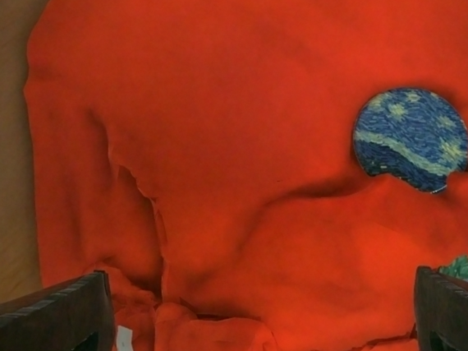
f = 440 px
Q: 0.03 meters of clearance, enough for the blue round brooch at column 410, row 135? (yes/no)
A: No
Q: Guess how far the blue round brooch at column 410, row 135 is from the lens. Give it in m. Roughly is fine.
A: 0.16 meters
